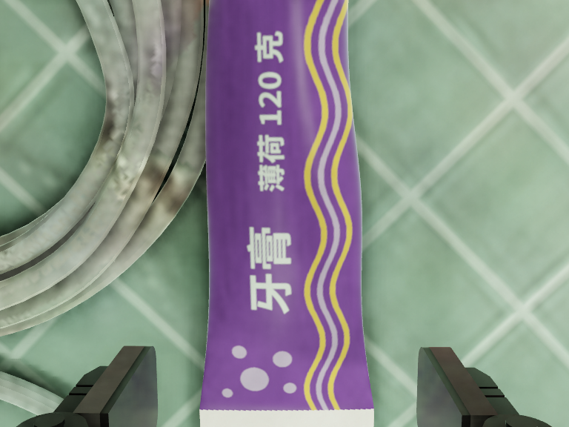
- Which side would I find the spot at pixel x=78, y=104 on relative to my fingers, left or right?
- The spot at pixel x=78, y=104? left.
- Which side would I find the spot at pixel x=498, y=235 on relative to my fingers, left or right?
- The spot at pixel x=498, y=235? right.
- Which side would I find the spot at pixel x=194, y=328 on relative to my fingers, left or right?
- The spot at pixel x=194, y=328? left.
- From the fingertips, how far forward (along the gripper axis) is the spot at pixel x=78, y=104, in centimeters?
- Approx. 3.5 cm.
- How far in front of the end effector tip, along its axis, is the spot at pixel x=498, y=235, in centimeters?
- 3.6 cm ahead.
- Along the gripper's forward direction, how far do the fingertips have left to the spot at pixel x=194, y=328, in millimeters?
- 36 mm ahead.
